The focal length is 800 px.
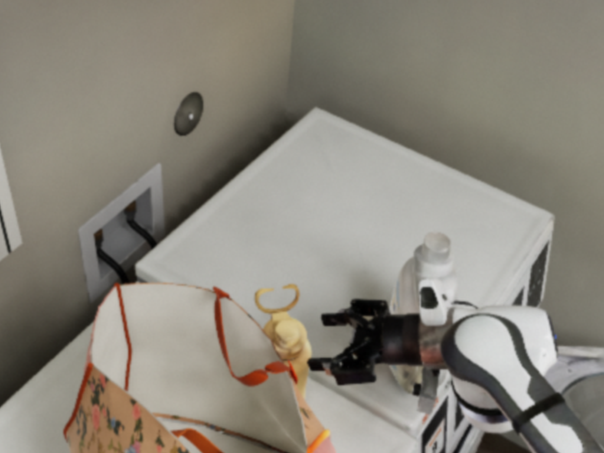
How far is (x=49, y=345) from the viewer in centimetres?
173.5

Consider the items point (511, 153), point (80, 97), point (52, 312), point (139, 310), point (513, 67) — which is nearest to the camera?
point (139, 310)

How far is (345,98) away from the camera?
2182 mm

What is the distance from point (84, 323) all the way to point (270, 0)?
0.894 meters

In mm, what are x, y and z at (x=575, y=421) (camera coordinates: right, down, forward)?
(305, 218, 908)

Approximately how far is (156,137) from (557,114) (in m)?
0.910

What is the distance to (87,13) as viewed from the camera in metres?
1.404

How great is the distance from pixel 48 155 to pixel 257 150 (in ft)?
2.868

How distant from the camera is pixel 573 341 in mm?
2229

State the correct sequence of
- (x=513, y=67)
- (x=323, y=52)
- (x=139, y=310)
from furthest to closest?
(x=323, y=52) → (x=513, y=67) → (x=139, y=310)

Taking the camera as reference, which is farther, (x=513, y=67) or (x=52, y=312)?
(x=513, y=67)

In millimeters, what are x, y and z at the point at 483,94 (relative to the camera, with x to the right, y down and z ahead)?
(431, -313, 1945)

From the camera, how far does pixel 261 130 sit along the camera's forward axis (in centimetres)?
223.7

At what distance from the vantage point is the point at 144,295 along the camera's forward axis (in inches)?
47.29

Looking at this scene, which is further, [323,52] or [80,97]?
[323,52]

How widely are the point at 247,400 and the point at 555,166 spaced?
103.5 centimetres

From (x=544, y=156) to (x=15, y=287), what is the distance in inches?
48.81

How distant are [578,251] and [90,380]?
1.386m

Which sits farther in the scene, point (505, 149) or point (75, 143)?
point (505, 149)

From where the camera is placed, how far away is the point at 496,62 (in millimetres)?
1879

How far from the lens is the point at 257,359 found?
4.018 feet

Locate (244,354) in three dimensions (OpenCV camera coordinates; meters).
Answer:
(-0.090, 0.198, 1.242)

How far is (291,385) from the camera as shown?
1.132 m
